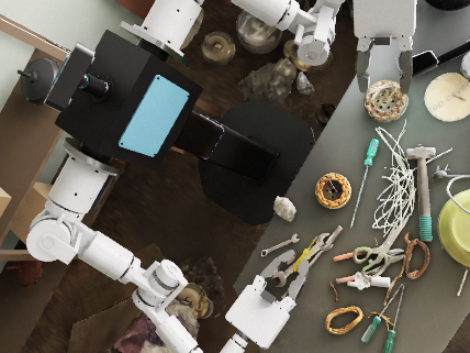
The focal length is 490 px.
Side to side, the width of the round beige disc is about 15 centimeters.
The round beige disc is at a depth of 148 centimeters.
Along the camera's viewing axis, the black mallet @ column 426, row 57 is 148 centimeters out.
